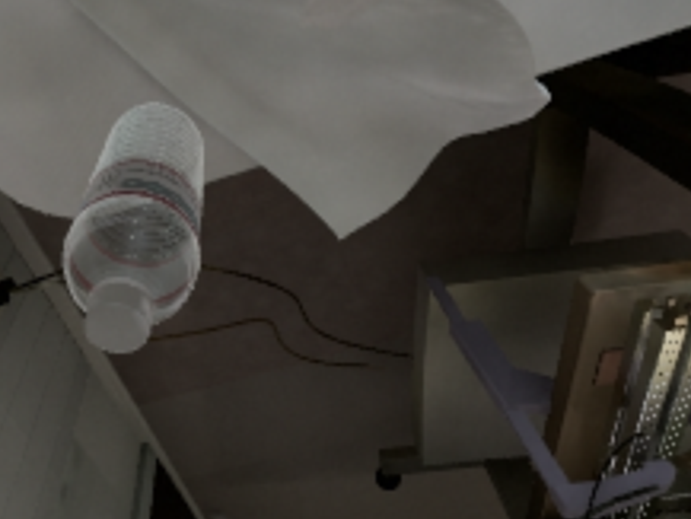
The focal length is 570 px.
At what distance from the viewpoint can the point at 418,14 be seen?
0.201m

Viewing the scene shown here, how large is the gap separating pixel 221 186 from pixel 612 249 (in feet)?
2.460

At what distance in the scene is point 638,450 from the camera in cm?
55.8

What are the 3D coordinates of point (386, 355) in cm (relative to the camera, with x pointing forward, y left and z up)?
(155.8, -7.7, -24.4)

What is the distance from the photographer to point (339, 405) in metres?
1.633

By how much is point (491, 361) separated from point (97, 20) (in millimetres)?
507

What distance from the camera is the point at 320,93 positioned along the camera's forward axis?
0.328m

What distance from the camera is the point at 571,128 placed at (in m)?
1.102

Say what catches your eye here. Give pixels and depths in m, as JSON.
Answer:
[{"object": "water bottle", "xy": [132, 189], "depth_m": 0.245}]

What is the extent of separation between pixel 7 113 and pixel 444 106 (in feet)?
0.895

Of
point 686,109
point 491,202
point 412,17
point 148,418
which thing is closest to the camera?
point 412,17

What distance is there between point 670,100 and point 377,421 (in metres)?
1.114

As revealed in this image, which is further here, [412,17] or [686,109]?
[686,109]

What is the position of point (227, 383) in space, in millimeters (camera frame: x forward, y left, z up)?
(1515, 335, -333)

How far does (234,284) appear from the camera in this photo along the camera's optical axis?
1344 millimetres

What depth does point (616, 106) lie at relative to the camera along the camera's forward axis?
0.866 meters

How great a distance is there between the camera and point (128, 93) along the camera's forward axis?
34.9 centimetres
